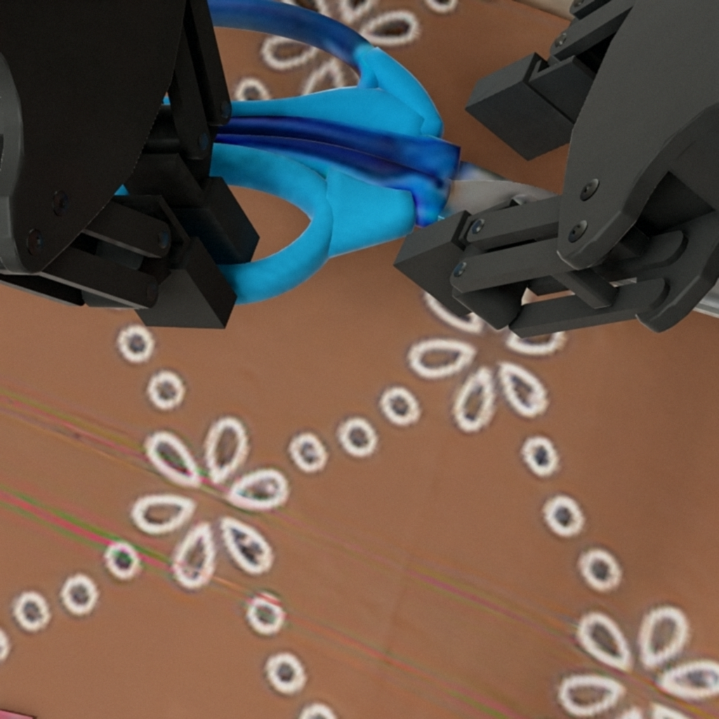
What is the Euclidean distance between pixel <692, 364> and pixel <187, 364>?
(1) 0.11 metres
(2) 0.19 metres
(1) 0.11 metres

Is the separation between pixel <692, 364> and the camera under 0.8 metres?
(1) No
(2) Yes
(2) Yes

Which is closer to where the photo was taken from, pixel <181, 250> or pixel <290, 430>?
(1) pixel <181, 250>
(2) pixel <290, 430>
(1) pixel <181, 250>

